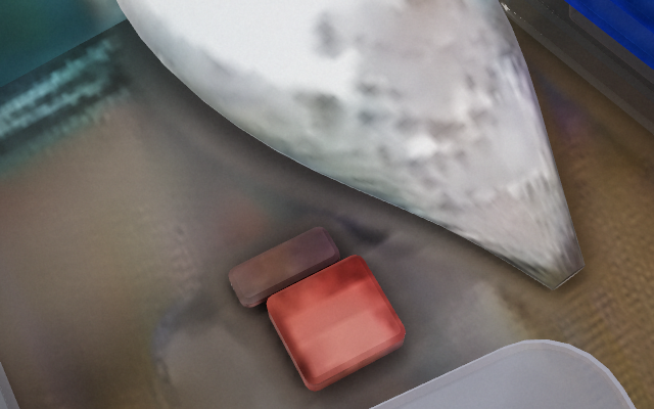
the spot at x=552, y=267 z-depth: 364 mm
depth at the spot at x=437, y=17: 373 mm
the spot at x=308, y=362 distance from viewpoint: 344 mm
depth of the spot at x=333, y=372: 343 mm
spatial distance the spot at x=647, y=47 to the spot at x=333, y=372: 179 mm
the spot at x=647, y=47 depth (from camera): 369 mm
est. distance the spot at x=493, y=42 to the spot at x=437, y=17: 26 mm
